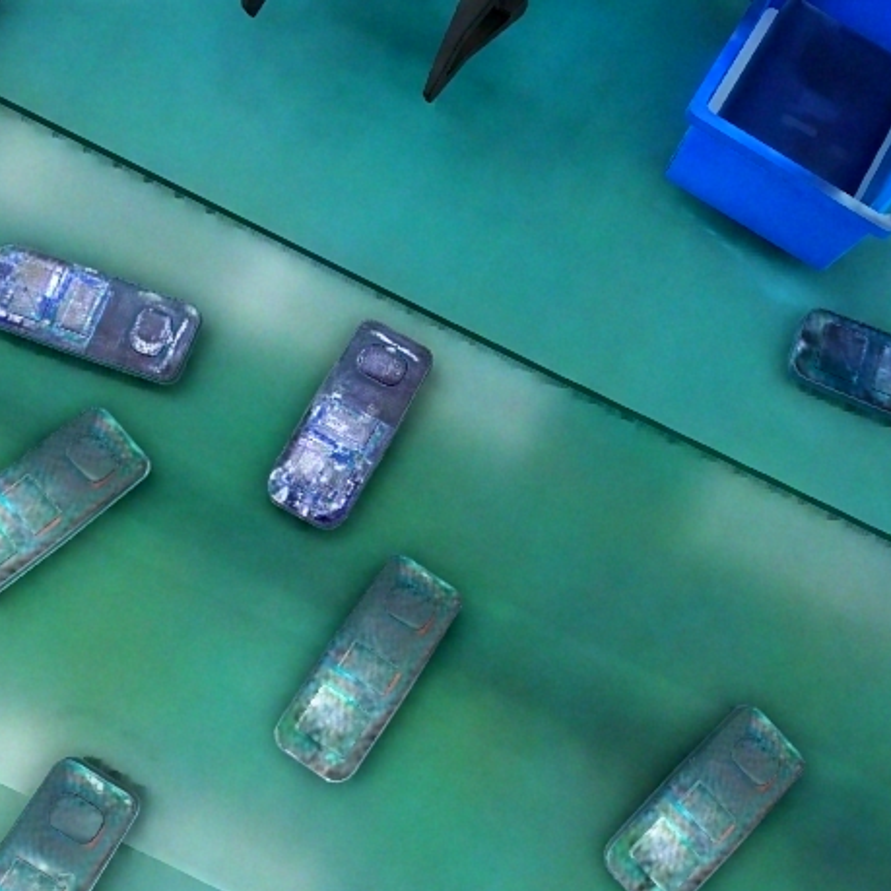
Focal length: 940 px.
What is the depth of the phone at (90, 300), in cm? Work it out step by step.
Actual span ≈ 5.0 cm
Edges: (71, 355), (102, 269)
Span in the image = sqrt((102 - 71)^2 + (355 - 269)^2) = 91 px
Distance from the camera = focal length * actual span / span in the image = 940 * 5.0 / 91 = 51.6 cm
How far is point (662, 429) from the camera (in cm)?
54.0
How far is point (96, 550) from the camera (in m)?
0.491
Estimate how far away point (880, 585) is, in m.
0.538
